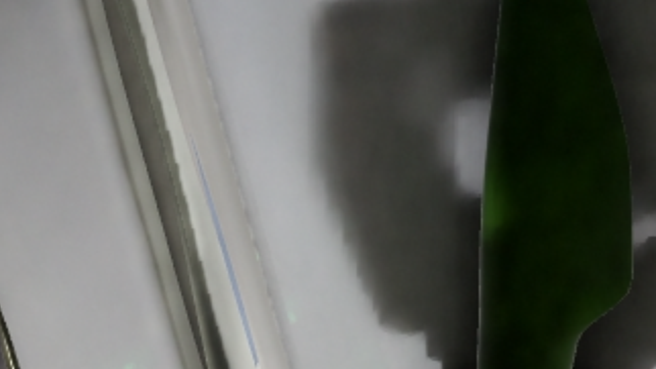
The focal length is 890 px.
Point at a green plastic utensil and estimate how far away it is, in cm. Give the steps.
Pixel: (565, 255)
Endpoints: (480, 244), (633, 248)
Apparent size = √((633 - 480)² + (248 - 244)²) = 153 px
Actual size ≈ 2.5 cm
Distance from the camera = focal length · actual size / apparent size = 890 · 2.5 / 153 = 14.5 cm
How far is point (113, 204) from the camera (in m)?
0.190
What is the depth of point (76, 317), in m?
0.207
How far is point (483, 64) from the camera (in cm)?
16.0
